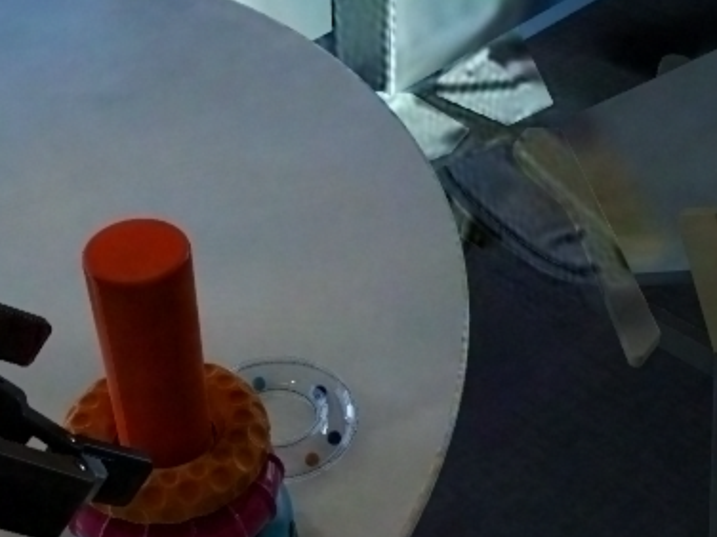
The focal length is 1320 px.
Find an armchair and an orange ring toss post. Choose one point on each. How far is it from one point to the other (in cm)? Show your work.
Armchair: at (597, 229), depth ≈ 167.9 cm
Orange ring toss post: at (140, 343), depth ≈ 48.9 cm
Offset across the image ≈ 51.3 cm
Depth offset = 167.9 - 48.9 = 119.0 cm
Distance = √(offset across the image² + depth offset²) = √(51.3² + 119.0²) = 129.6 cm
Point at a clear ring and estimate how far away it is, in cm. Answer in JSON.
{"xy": [267, 376], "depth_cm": 68.7}
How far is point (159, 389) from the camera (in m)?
0.51
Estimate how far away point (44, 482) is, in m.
0.42
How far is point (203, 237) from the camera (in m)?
0.80
